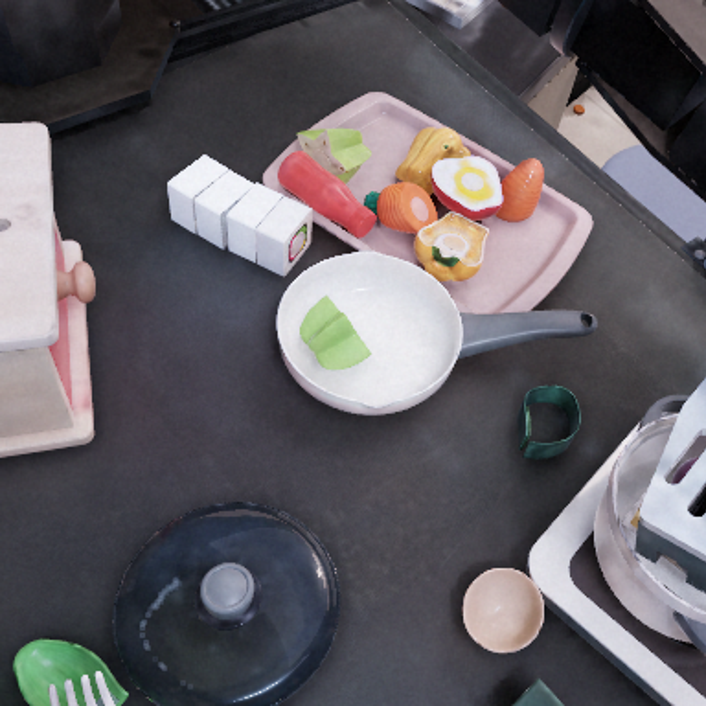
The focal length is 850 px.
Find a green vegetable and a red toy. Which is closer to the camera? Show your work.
Green vegetable: at (324, 333), depth: about 50.8 cm
Red toy: at (337, 201), depth: about 59.2 cm
Compare the depths: 50.8 < 59.2
Closer: green vegetable
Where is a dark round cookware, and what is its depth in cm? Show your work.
Pixel: (221, 644)
Endpoints: (113, 603), (340, 603)
Size in pixels = 340 - 113 = 227 px
Real size: about 11.3 cm
Distance = focal length * real size / size in pixels = 850 * 11.3 / 227 = 42.3 cm
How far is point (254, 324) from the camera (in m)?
0.553
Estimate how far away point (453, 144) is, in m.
0.647
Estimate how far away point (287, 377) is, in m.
0.535
